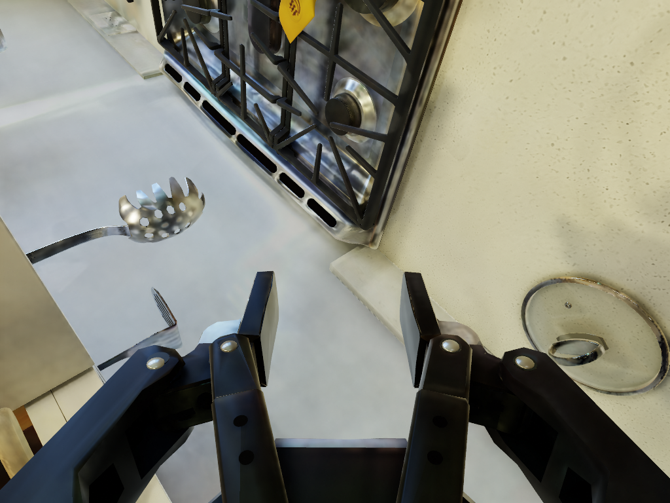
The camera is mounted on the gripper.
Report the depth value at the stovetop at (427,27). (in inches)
19.8 in.
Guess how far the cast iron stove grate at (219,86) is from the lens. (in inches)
37.1 in.
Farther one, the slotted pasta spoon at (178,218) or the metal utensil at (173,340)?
The metal utensil.
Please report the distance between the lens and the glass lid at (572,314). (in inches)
21.7 in.
